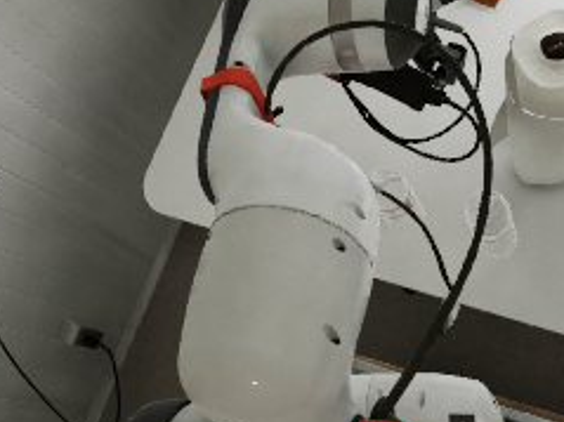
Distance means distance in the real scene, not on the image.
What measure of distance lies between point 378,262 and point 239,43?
0.662 meters

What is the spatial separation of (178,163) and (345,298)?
1.041m

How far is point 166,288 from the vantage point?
2195 millimetres

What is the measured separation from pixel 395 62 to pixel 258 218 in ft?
0.795

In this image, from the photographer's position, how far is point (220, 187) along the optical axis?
0.458m

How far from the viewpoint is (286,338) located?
0.367 metres

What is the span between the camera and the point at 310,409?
1.231 feet

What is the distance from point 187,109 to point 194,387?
110.8 cm

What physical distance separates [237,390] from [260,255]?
0.073m

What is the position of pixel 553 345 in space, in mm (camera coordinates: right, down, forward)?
(675, 333, 1700)

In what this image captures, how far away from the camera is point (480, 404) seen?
67.6 centimetres

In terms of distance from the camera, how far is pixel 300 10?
568mm

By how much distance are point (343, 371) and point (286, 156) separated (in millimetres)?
136

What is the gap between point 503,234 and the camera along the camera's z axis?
0.980 meters

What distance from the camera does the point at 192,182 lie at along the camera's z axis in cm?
136.5

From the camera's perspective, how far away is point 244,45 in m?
0.568

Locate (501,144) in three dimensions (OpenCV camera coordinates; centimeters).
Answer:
(37.2, -11.2, 114.3)

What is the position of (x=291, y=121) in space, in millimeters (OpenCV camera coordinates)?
(19, -175, 1323)
